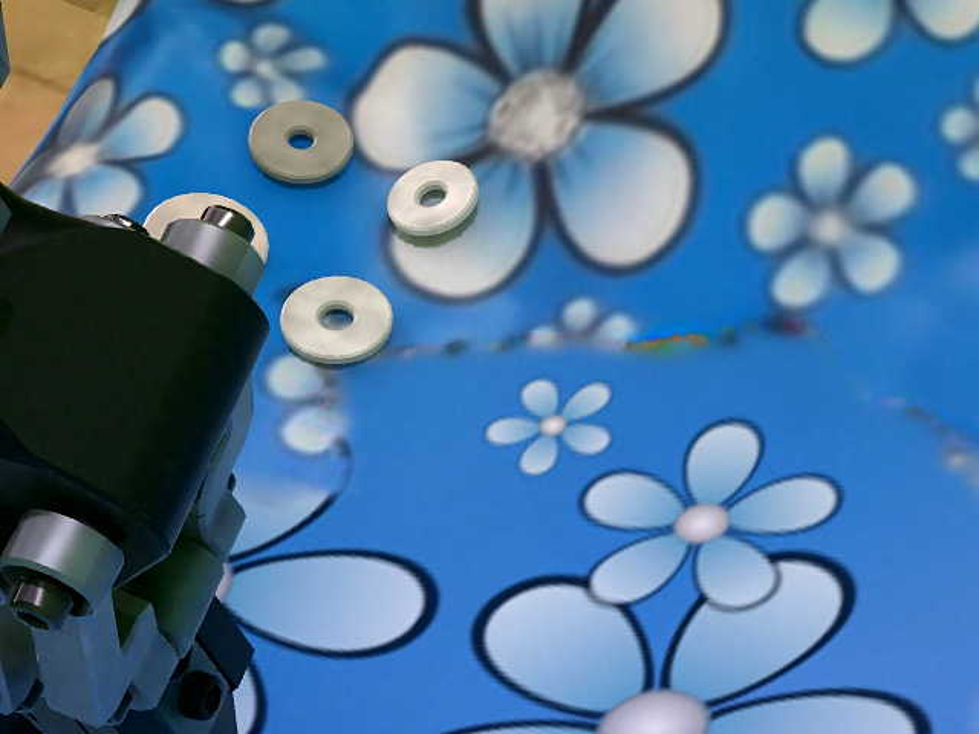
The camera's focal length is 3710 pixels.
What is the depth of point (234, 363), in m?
0.332
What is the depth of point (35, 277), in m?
0.325
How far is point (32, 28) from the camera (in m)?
1.042
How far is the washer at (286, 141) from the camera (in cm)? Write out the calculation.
Physical size ≈ 1.6 cm
Opposite edges: (247, 141), (353, 141)
Size in the image = 353 − 247 = 106 px
Distance = focal length × physical size ÷ size in the image = 3710 × 1.6 ÷ 106 = 56.0 cm
